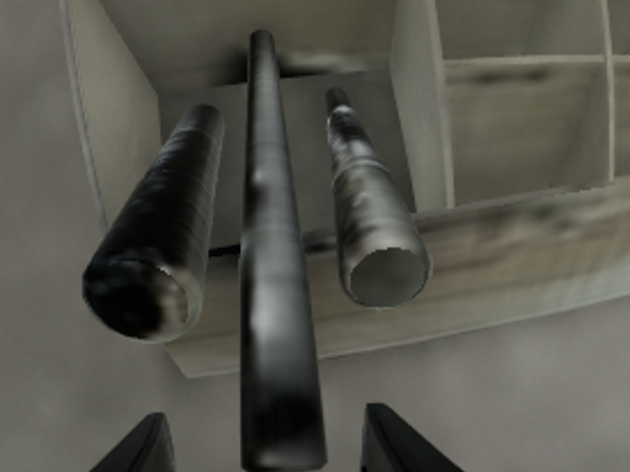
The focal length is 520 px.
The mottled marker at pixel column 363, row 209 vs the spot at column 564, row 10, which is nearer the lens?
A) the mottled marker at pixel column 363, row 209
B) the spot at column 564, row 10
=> A) the mottled marker at pixel column 363, row 209
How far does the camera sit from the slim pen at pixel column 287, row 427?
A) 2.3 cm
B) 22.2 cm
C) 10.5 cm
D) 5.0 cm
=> C) 10.5 cm
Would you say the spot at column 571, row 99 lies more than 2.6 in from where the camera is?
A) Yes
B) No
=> A) Yes
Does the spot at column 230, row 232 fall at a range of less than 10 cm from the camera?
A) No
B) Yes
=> A) No
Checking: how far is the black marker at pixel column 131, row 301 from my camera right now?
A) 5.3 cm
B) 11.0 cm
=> B) 11.0 cm
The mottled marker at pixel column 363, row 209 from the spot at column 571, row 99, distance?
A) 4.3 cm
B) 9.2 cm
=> B) 9.2 cm
